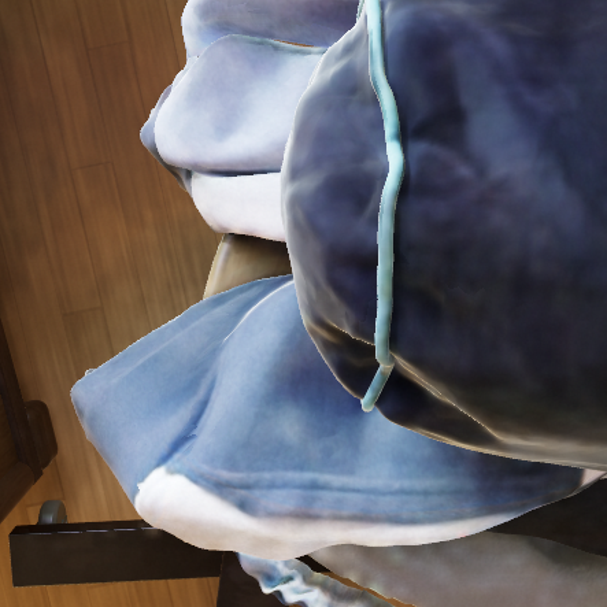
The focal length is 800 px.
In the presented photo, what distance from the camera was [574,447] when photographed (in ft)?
0.793

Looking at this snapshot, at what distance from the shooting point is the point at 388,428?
0.373 meters

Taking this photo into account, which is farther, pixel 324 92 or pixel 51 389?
pixel 51 389

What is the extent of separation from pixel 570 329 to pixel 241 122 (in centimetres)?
22.2

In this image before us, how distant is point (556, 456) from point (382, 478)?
116 mm

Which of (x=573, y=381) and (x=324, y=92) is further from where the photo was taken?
(x=324, y=92)

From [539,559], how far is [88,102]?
775mm

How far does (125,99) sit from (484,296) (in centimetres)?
92.2

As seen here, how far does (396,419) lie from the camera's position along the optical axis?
0.893 ft

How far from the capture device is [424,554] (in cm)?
65.4

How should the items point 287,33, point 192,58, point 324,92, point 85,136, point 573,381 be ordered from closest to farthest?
point 573,381 → point 324,92 → point 287,33 → point 192,58 → point 85,136

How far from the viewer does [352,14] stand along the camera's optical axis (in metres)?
0.345

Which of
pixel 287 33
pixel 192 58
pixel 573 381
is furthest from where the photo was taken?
pixel 192 58

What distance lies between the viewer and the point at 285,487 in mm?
364

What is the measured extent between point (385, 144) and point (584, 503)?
384 mm

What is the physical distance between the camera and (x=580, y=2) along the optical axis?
0.729 ft

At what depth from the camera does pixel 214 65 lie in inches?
15.13

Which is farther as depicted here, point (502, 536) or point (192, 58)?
point (502, 536)

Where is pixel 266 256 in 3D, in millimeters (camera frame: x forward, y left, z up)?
(432, 20, 25)

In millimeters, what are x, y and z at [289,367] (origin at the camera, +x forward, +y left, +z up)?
(369, 6, -30)

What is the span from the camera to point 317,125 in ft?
0.782

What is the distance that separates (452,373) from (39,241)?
0.942 m

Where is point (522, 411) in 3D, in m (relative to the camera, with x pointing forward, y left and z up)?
(0.224, -0.061, -0.030)
